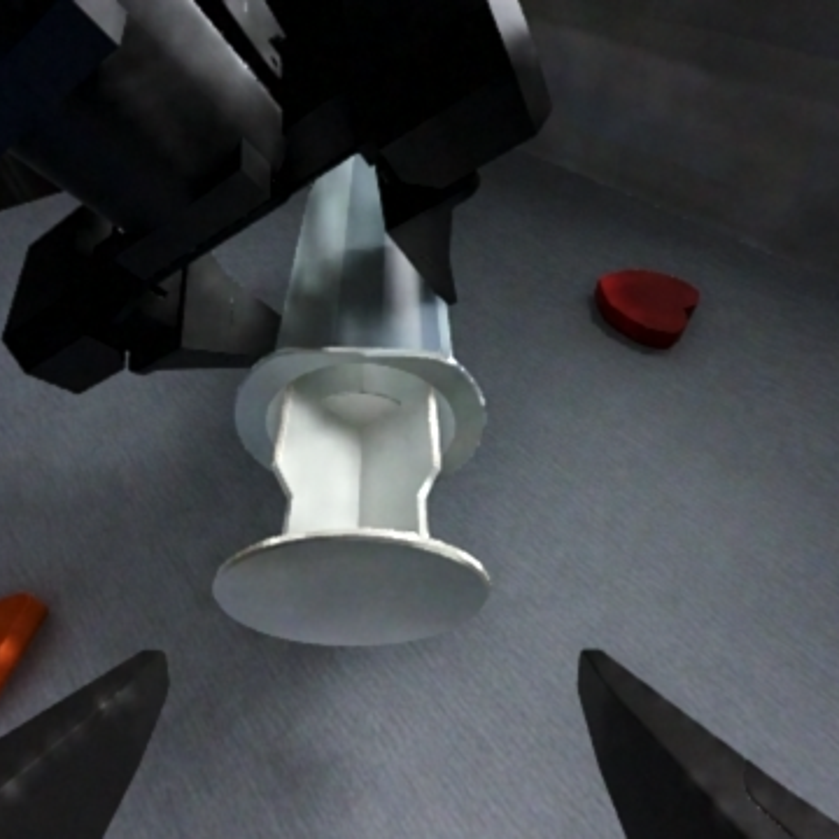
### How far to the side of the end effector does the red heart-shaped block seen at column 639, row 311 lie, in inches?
5.8 in right

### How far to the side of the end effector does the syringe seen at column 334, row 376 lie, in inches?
0.7 in left

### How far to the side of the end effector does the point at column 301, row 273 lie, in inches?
1.3 in left

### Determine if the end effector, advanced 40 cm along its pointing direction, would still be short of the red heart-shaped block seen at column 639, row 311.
no

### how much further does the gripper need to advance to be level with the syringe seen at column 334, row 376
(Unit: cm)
approx. 8.2 cm

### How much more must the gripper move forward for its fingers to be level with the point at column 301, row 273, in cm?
approx. 10.9 cm

